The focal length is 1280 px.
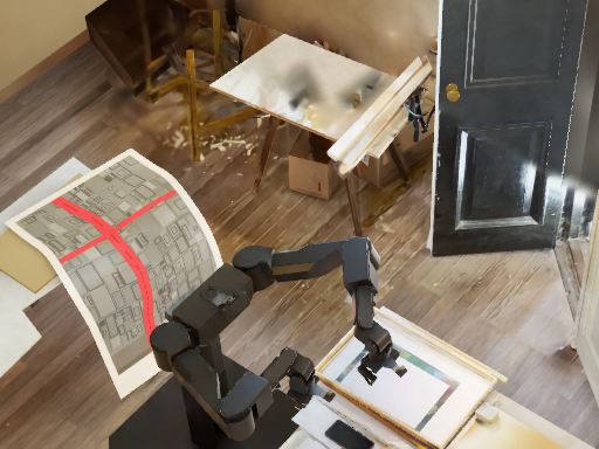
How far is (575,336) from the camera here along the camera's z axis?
16.605ft

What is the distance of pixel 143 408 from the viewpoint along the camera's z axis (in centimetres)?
479.9

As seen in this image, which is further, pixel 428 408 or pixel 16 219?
pixel 16 219

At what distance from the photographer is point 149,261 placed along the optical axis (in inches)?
190.26

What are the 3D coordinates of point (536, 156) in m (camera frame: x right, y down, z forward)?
(0.954, -0.276, 5.153)

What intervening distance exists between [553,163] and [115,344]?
6.230 feet

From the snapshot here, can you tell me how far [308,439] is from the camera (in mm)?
3959

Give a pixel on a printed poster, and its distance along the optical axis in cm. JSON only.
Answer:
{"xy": [110, 216], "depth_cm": 492.9}

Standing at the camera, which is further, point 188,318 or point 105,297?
point 105,297

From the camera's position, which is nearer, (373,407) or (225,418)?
(225,418)

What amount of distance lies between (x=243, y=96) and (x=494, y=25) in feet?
3.841

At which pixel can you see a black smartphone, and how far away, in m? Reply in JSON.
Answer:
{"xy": [336, 435], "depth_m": 3.958}

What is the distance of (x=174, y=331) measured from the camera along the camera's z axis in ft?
12.886

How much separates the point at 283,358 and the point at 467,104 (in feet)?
5.114

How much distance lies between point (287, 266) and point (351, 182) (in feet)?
4.744

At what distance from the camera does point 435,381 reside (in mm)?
4066

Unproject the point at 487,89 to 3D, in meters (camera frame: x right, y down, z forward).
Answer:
(0.716, -0.515, 4.877)

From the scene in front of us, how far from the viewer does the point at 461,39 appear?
4690mm

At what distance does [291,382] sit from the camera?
3.876 meters
